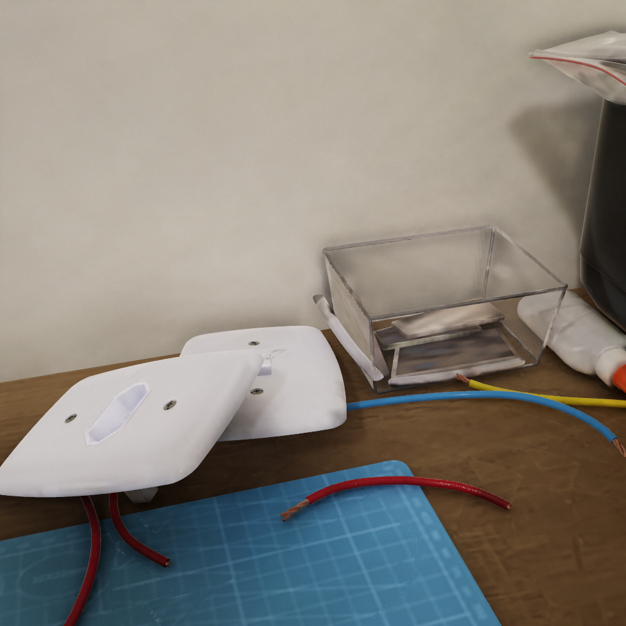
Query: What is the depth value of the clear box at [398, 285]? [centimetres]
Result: 47.4 cm
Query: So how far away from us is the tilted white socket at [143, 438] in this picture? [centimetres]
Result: 30.9 cm
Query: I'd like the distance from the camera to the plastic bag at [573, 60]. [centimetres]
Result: 39.1 cm
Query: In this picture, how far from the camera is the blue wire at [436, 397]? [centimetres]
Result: 40.4 cm
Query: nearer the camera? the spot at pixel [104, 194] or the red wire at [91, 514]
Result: the red wire at [91, 514]
